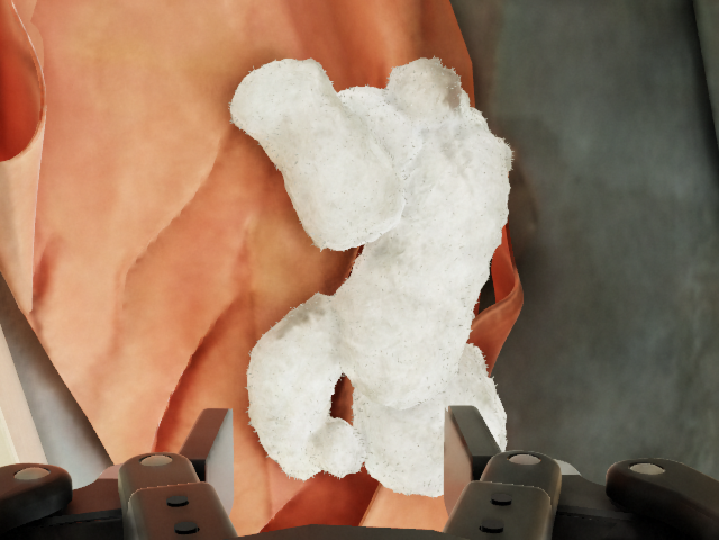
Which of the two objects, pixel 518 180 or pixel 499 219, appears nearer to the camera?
pixel 499 219

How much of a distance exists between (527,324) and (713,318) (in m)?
0.129

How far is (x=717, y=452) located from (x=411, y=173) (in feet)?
1.008

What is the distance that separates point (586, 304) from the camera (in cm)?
49.4

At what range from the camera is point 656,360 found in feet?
1.692

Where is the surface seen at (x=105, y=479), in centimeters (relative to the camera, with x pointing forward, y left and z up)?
(15.0, 4.3, -3.6)

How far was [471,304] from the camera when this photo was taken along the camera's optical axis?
0.351 m

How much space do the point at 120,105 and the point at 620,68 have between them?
0.286 metres

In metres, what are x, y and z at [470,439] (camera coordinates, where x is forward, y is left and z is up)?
(0.163, -0.020, -0.031)

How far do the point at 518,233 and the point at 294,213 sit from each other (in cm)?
15.9

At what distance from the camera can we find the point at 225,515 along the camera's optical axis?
11.2cm

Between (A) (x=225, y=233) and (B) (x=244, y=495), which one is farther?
(B) (x=244, y=495)

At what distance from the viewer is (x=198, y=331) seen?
0.374 m

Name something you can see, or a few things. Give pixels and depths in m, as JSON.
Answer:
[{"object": "white plush toy", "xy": [424, 142], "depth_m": 0.346}]

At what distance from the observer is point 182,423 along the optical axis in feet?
1.272

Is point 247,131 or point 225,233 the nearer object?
point 247,131

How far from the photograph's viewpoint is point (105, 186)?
0.343 meters

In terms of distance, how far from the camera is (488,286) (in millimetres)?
469
